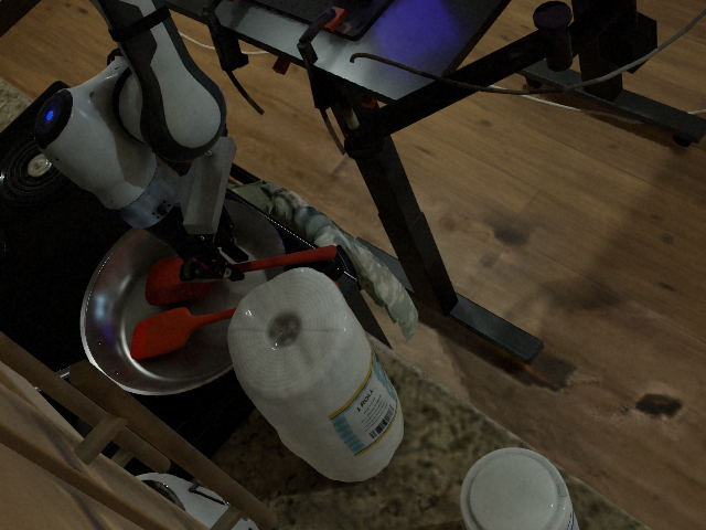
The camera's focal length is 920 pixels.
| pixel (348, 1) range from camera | 4.5ft. |
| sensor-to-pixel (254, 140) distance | 9.0ft. |
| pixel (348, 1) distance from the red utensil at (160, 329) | 1.8ft. |
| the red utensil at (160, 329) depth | 4.2ft. |
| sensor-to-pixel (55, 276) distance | 4.7ft. |
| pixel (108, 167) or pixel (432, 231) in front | Pixel (108, 167). |
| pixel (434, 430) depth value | 3.9ft. |
